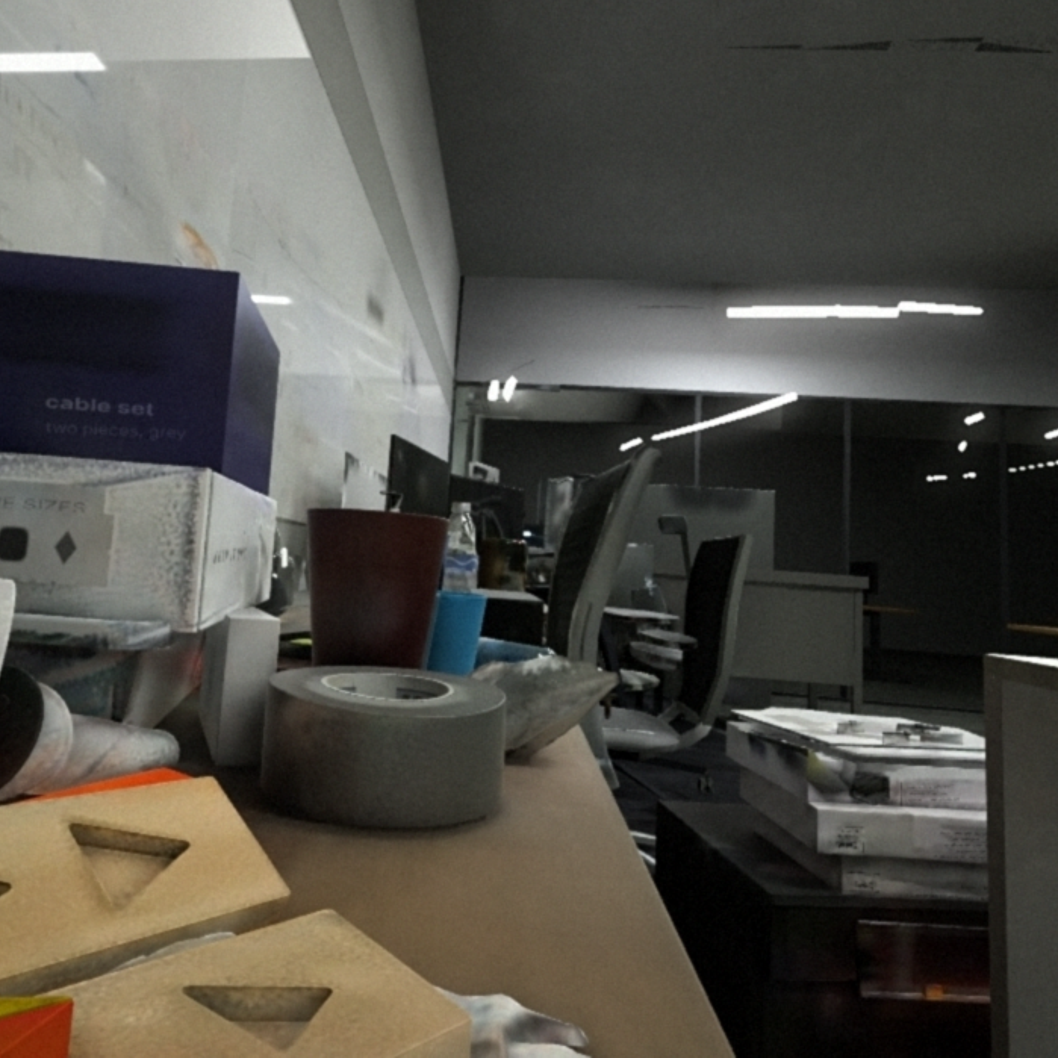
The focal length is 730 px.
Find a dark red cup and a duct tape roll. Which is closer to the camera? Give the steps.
Dark red cup: at (353, 598), depth ≈ 41.4 cm
Duct tape roll: at (413, 718), depth ≈ 29.4 cm
Depths: 29.4 < 41.4
Answer: duct tape roll
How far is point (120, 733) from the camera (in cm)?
30.8
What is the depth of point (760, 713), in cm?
106.3
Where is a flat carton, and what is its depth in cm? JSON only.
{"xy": [895, 825], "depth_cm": 84.8}
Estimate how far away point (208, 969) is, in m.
0.161
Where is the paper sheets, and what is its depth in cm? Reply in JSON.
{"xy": [942, 739], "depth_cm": 94.7}
